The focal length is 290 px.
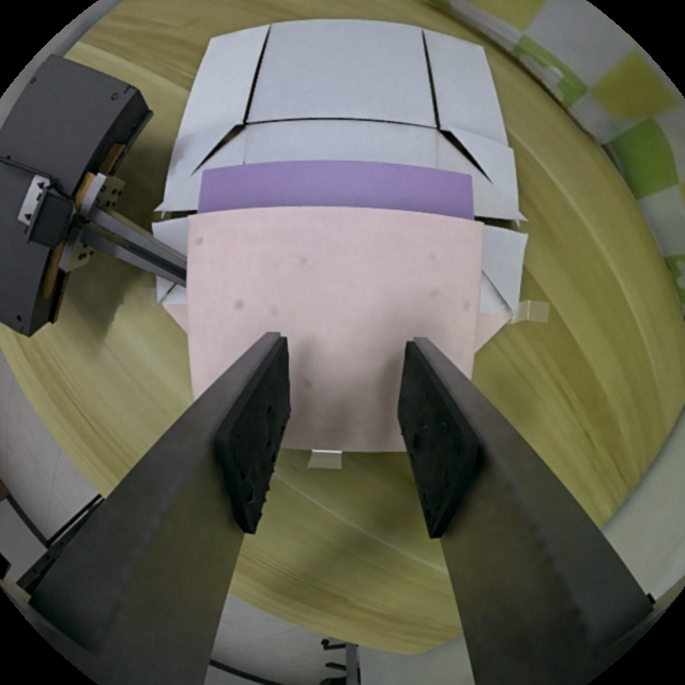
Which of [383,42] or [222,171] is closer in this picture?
[222,171]

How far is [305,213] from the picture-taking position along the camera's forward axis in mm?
99

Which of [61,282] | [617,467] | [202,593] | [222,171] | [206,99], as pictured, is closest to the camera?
[202,593]

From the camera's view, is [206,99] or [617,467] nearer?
[206,99]

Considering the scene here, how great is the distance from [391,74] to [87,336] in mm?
310

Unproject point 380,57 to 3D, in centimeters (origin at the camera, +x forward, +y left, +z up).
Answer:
(13.8, -2.8, 21.0)

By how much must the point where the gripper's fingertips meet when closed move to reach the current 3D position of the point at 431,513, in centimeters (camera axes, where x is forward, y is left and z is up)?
(-3.6, -1.5, -2.0)

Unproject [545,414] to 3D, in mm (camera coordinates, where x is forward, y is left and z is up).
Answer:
(187, -162, -58)

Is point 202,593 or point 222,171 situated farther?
point 222,171

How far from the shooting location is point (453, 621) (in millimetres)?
232

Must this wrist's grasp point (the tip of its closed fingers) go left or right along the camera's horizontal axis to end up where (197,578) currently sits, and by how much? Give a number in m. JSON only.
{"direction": "left", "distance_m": 0.018}

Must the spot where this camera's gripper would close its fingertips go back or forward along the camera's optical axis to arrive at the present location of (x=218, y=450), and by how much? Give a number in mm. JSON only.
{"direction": "back", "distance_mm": 44}

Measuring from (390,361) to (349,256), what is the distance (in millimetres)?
42

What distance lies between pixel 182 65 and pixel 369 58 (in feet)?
0.53

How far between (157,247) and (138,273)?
0.06 metres

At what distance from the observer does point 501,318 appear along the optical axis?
171mm

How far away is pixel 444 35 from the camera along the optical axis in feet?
0.44

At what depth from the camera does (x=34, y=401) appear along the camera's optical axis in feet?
0.60

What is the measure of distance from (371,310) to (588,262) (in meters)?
0.21

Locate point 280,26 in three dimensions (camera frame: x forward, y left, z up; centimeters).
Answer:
(13.1, 5.0, 25.9)

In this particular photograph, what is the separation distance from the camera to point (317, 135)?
0.15 metres

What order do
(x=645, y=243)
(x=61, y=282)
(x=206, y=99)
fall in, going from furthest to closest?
(x=645, y=243) > (x=206, y=99) > (x=61, y=282)

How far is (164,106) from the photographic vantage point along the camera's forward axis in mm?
148

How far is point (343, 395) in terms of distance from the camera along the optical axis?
0.11 m

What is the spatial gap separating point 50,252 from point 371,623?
0.45 m

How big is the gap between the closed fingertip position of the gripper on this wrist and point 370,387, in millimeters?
36

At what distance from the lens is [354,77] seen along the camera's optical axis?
0.14 metres
